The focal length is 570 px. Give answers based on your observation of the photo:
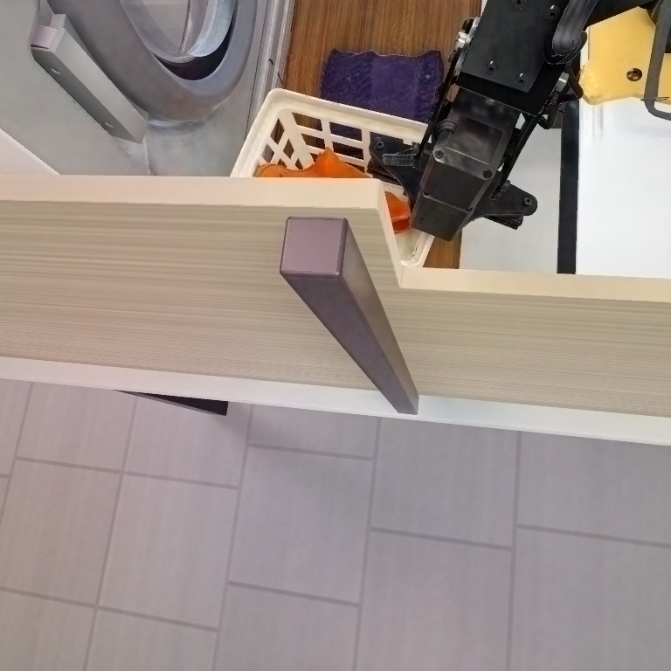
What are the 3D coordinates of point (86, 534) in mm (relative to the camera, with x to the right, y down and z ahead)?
(-597, 476, 1372)

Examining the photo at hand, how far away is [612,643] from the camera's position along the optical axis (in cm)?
111.3

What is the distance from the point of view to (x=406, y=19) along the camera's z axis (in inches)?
20.24

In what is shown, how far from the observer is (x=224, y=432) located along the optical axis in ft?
4.48

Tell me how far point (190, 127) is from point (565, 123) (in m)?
0.24

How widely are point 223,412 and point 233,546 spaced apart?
302 mm

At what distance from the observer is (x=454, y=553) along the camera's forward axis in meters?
1.21

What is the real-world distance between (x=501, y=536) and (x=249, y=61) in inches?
41.59

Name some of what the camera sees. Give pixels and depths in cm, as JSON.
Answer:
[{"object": "white plastic basket", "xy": [261, 128], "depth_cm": 41.7}]

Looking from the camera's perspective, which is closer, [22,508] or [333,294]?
[333,294]

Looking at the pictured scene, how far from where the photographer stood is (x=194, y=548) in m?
1.31

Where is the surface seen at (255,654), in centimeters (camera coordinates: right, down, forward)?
(-17.2, 68.8, 123.5)

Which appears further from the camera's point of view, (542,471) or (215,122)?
(542,471)

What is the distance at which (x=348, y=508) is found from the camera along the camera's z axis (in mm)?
1269

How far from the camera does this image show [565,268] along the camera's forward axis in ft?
1.14

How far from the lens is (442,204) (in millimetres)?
285

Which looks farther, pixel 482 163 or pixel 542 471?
pixel 542 471

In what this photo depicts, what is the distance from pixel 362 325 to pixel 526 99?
4.21 inches
